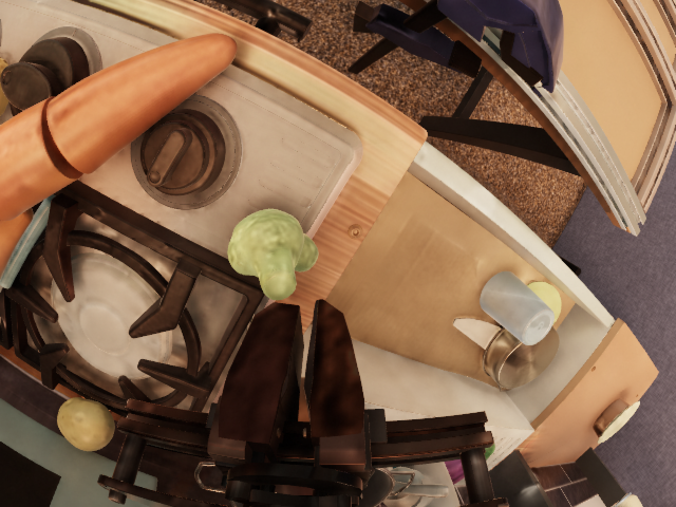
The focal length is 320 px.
Query: Between the yellow oval food at (94, 419) and the knob at (184, 163), what's the distance? Reply in plain English.
Result: Just about 15.2 cm.
Query: What's the spatial distance between the green broccoli at (273, 255) and the cream plate at (608, 431)? Reply in plain English.
Result: I'd say 59.3 cm.
Query: Order the large orange carrot at (39, 170) and the spot at (162, 355) by distance to the camera: which is closest? Reply in plain English.
Result: The large orange carrot at (39, 170) is closer.
